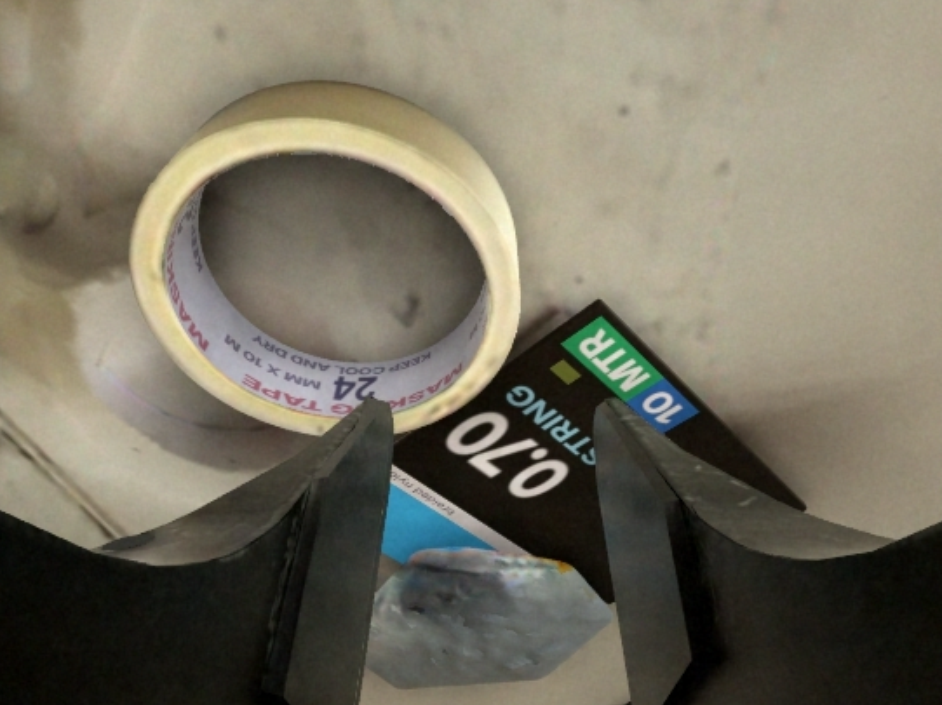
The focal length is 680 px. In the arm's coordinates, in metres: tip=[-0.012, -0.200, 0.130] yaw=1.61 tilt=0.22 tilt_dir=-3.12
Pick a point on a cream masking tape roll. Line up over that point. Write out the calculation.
Cream masking tape roll: at (272, 383)
Going straight down, the gripper lands at: (488, 263)
Gap right in the picture ≈ -0.060 m
Gap up in the picture ≈ -0.029 m
Picture right, in the arm's axes = (cos(yaw), sin(yaw)) = (cos(1.61), sin(1.61)) = (-0.039, 0.999)
Picture up, in the arm's axes = (-sin(yaw), cos(yaw)) = (-0.999, -0.039)
Move = gap right * picture right + gap up * picture up = -0.060 * (-0.039, 0.999) + (-0.029) * (-0.999, -0.039) = (0.031, -0.059) m
Target = tip + move = (-0.012, -0.200) + (0.031, -0.059) = (0.019, -0.259) m
Length of the move = sqrt(0.031^2 + (-0.059)^2) = 0.067 m
Lined up before moving (within 0.02 m)? 0.067 >= 0.02, so no
